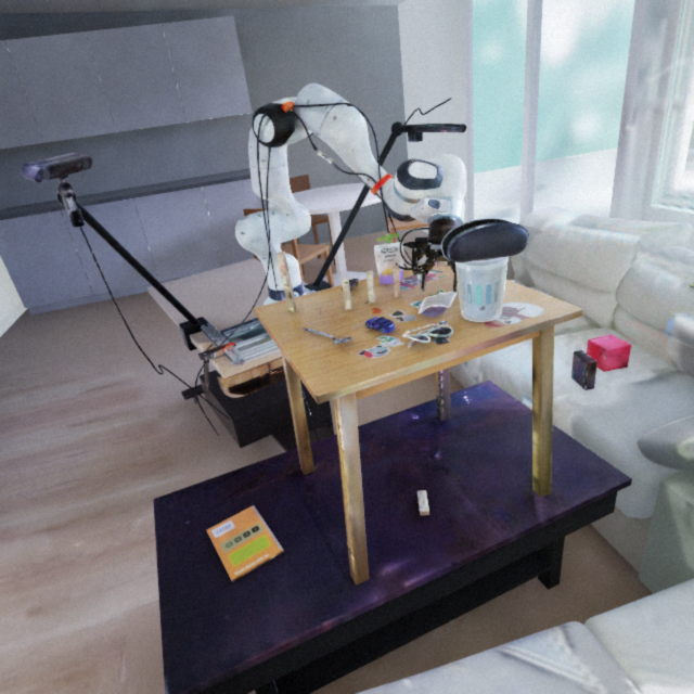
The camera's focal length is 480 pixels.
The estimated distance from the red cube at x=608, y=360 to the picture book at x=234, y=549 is 148 centimeters.
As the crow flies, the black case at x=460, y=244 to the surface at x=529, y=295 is 30 centimeters.
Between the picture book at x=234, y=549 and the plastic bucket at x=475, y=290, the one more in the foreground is the plastic bucket.
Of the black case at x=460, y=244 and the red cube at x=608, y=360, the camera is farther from the red cube.
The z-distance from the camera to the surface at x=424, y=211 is 114 centimeters.
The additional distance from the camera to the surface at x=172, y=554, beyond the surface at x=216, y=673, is 28 centimeters.
